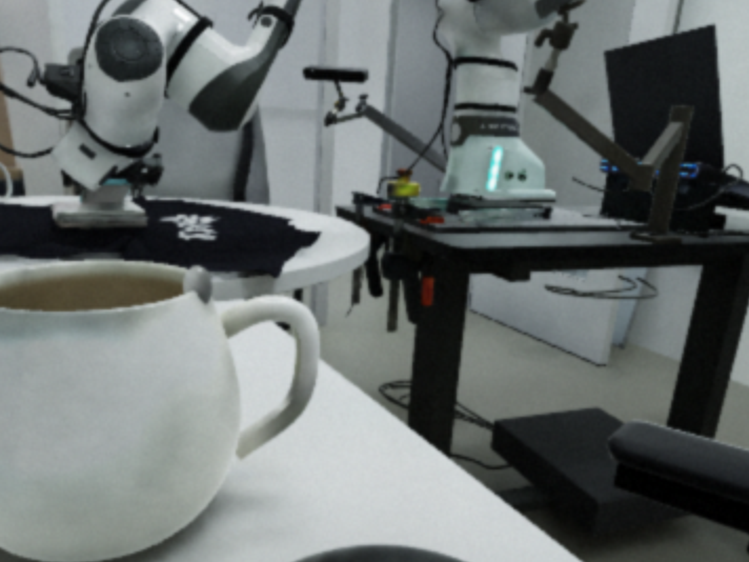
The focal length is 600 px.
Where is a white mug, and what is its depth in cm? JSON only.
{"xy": [89, 354], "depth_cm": 19.4}
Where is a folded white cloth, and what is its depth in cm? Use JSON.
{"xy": [106, 213], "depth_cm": 91.8}
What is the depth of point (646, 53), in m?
1.216
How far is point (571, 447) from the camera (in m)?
1.527
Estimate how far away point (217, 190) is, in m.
1.483
